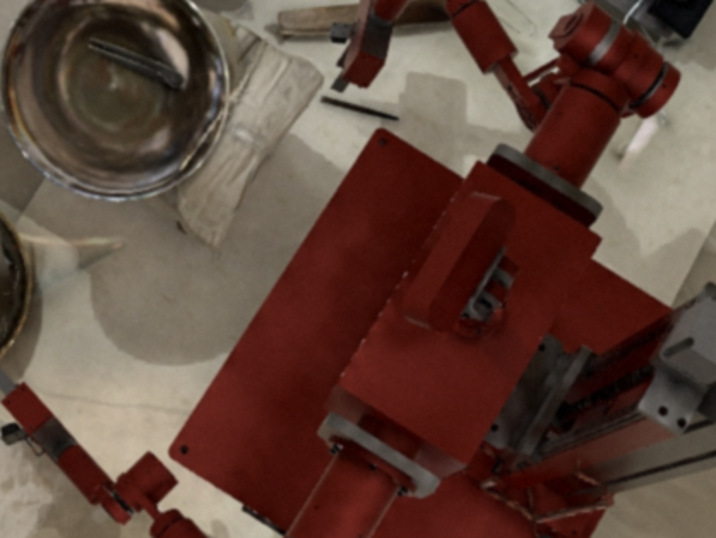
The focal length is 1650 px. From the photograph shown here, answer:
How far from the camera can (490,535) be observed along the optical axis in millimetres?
2301

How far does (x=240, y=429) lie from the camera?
2298 millimetres

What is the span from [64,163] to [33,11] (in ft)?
0.70

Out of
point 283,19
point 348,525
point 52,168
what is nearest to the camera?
point 348,525

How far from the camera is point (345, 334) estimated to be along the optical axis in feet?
7.67

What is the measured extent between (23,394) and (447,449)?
75.9cm

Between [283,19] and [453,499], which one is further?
[283,19]

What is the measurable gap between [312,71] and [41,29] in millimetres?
388

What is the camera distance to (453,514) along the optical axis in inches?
90.63

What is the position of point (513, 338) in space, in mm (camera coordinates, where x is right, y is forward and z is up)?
(172, 1828, -77)

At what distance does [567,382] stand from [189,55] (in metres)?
0.76

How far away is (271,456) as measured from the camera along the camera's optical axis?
7.527 ft

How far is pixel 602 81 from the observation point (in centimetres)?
195.2

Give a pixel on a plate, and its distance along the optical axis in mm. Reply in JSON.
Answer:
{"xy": [72, 88], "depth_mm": 2313}

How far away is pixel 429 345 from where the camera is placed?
181.8cm

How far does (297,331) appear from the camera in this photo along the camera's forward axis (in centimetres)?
233.1

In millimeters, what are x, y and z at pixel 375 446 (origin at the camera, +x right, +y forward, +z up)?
(20, 1807, -193)
